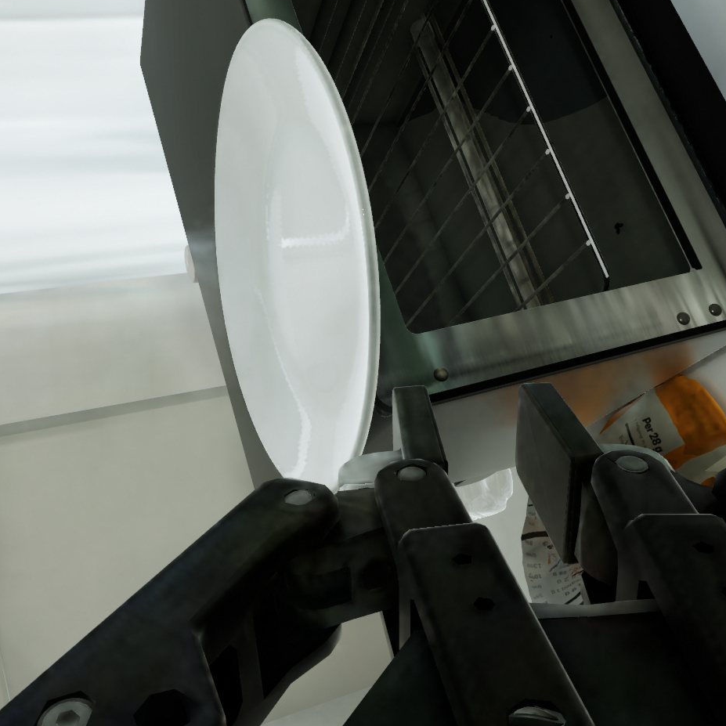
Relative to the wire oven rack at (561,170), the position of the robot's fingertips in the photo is lower.
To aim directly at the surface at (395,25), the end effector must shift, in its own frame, up.
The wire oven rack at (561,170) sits 218 millimetres from the gripper's fingertips.
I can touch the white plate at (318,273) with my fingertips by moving 33 millimetres to the left, 4 millimetres up and 132 millimetres forward.
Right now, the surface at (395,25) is 360 millimetres from the gripper tips.
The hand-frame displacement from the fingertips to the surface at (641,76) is 122 millimetres to the right, 73 millimetres up and 235 millimetres forward.
